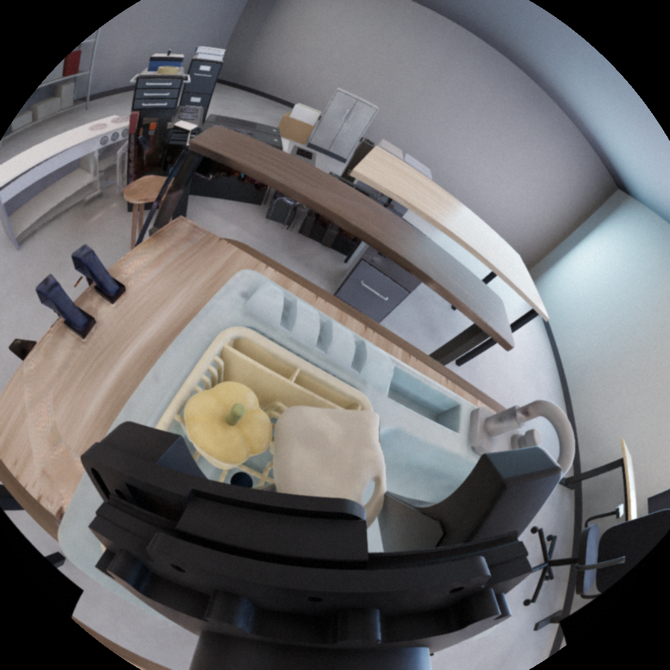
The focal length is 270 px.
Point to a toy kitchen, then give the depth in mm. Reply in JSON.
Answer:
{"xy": [75, 180], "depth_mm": 834}

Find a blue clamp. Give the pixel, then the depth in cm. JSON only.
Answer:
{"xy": [87, 256], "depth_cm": 18.0}

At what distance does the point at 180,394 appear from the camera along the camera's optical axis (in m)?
0.138

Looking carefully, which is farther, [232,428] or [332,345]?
[332,345]

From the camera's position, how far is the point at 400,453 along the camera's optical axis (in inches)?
9.30

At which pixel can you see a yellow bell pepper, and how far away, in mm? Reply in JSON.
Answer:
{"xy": [211, 413], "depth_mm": 127}

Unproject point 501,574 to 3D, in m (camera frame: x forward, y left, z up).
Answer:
(0.025, -0.027, -0.039)

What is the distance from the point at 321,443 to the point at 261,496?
10.1cm

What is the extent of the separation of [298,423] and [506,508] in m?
0.113

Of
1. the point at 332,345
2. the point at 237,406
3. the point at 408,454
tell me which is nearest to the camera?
the point at 237,406

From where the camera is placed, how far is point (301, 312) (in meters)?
0.198

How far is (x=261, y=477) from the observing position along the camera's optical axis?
181 mm

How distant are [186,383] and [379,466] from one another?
0.121 meters

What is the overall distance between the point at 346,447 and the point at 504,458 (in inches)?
3.84

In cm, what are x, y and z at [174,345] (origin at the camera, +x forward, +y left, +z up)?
(15.6, 10.8, -0.7)

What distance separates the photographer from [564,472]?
0.156 meters

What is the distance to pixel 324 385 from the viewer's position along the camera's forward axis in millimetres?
196

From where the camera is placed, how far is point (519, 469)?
0.136 ft

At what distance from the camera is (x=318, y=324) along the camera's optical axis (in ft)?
0.657

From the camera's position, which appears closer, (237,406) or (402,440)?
(237,406)

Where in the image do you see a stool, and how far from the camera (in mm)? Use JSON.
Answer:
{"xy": [146, 194], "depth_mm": 654}
